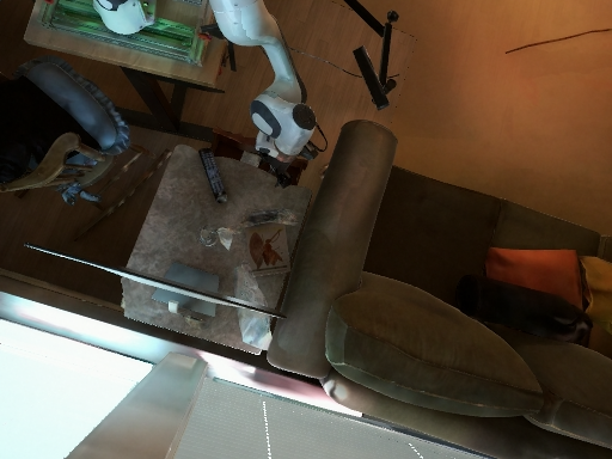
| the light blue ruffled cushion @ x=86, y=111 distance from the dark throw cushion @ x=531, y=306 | 1.85 metres. |
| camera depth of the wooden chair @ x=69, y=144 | 1.11 metres. |
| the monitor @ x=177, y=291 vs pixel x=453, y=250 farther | Pixel x=453, y=250. |
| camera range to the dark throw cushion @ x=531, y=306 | 1.28 metres. |
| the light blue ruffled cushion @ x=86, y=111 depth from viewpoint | 1.33 metres. |
